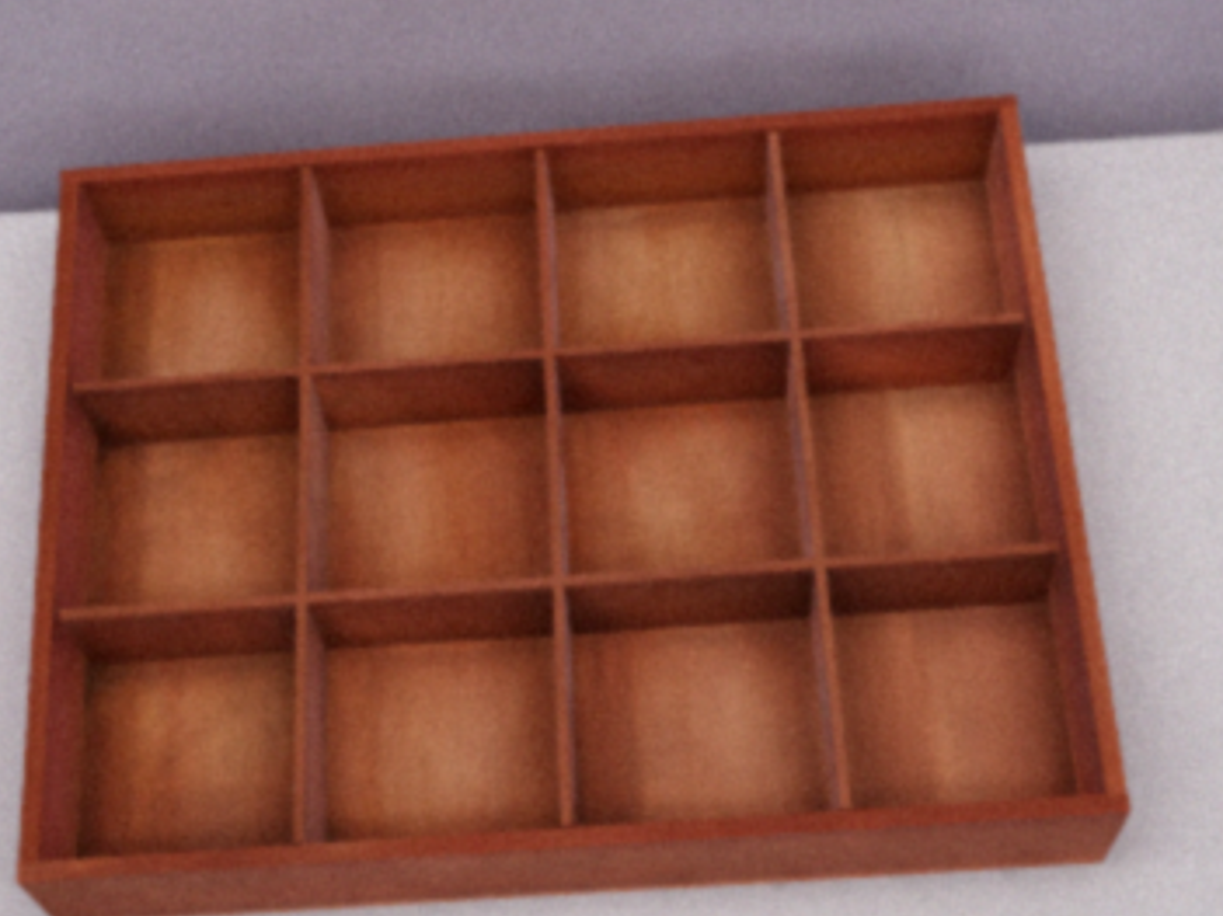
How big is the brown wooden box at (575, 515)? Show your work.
Real size ≈ 34.8 cm
Opposite edges: (38, 556), (1076, 477)
Size in the image = sqrt((1076 - 38)^2 + (556 - 477)^2) = 1041 px
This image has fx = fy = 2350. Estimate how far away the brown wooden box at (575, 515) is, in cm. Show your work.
Distance from the camera = focal length * real size / size in the image = 2350 * 34.8 / 1041 = 78.6 cm
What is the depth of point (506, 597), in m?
0.76
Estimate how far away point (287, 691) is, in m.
0.79
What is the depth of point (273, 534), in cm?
81.7
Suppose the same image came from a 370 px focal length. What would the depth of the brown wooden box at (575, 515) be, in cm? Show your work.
Distance from the camera = focal length * real size / size in the image = 370 * 34.8 / 1041 = 12.4 cm
